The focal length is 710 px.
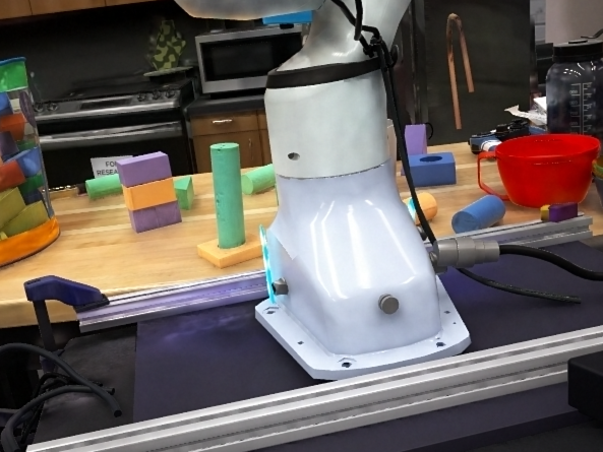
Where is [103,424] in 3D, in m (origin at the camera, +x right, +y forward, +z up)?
(-0.167, 0.592, -0.167)

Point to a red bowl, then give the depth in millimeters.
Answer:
(550, 182), 959 millimeters

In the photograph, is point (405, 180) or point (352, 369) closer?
point (352, 369)

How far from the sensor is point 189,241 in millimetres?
1049

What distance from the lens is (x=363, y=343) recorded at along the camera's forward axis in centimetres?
57.3

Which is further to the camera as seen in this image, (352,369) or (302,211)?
(302,211)

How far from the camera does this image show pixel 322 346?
594 mm

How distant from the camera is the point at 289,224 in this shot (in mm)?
636

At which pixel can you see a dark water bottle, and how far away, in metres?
(588,116), 1.037 metres

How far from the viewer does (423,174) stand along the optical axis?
3.808ft

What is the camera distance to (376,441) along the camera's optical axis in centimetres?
50.4

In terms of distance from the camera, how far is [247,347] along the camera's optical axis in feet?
2.175

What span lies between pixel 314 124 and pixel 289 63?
0.066 m

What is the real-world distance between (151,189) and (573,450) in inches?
30.74

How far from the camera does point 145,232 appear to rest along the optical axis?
1120mm

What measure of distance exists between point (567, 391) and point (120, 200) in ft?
3.255

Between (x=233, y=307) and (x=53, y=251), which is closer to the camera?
(x=233, y=307)

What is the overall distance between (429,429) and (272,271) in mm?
242

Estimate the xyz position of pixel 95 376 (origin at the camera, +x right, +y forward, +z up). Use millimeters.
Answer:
(-198, 673, -144)

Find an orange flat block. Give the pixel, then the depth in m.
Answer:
(246, 254), 0.936 m
